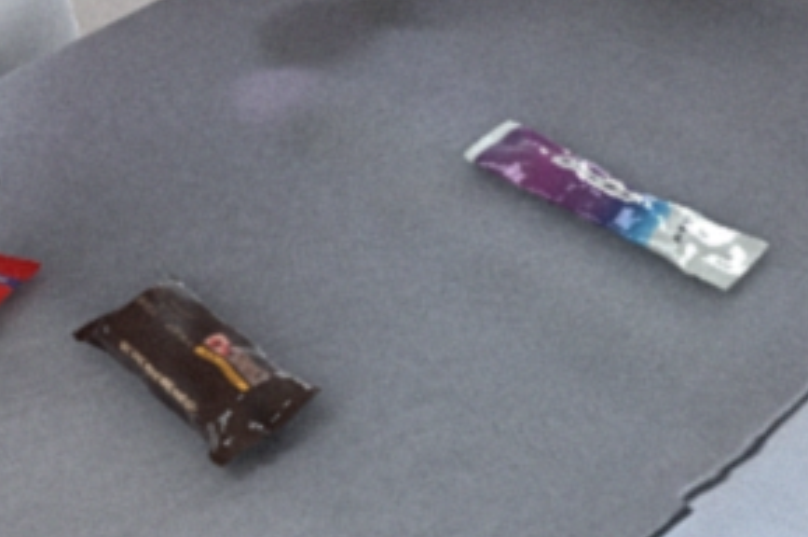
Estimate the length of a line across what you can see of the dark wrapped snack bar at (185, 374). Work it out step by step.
True span ~ 4.5 cm
Edge pixels: (161, 402), (230, 324)
Span in pixels = sqrt((230 - 161)**2 + (402 - 324)**2) = 104 px
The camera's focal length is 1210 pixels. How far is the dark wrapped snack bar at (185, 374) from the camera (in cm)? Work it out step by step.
Depth = focal length * true span / span in pixels = 1210 * 4.5 / 104 = 52.4 cm
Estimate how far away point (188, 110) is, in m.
0.667
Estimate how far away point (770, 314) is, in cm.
56.3
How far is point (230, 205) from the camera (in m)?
0.614
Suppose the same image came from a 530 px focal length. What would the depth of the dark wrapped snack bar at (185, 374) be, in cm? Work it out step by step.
Depth = focal length * true span / span in pixels = 530 * 4.5 / 104 = 22.9 cm
